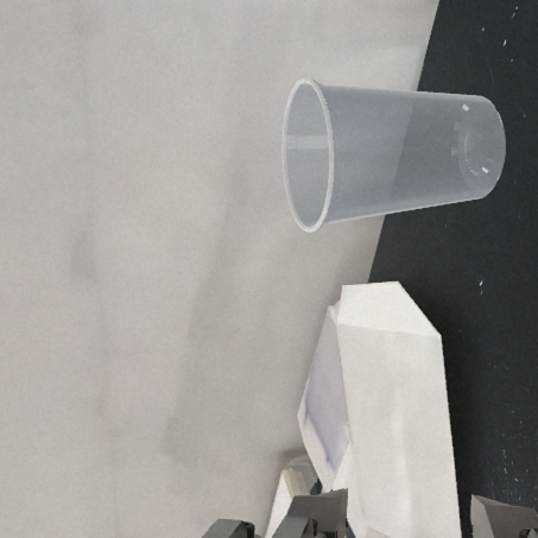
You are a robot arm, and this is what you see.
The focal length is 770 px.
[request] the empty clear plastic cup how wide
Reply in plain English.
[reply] My estimate is 6.8 cm.
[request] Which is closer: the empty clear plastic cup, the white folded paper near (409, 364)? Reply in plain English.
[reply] The empty clear plastic cup is closest.
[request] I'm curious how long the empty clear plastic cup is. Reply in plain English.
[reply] close to 12.9 cm
